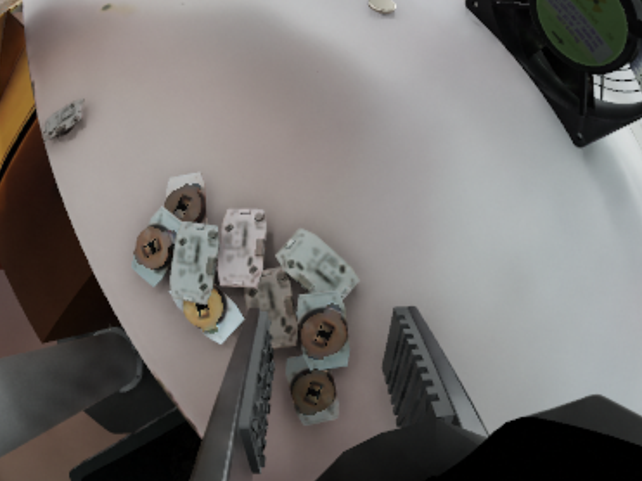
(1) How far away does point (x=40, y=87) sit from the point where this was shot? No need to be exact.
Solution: Its depth is about 13 centimeters.
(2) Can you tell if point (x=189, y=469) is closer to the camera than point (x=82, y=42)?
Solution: No
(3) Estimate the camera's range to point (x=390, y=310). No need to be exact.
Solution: Somewhere near 12 centimeters.
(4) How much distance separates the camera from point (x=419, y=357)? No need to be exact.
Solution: 7 centimeters from the camera.
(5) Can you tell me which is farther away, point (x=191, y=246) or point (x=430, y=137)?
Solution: Point (x=430, y=137) is further.
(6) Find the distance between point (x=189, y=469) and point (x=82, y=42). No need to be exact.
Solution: It's about 58 centimeters.
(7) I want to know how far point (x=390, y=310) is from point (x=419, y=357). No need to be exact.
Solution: 6 centimeters
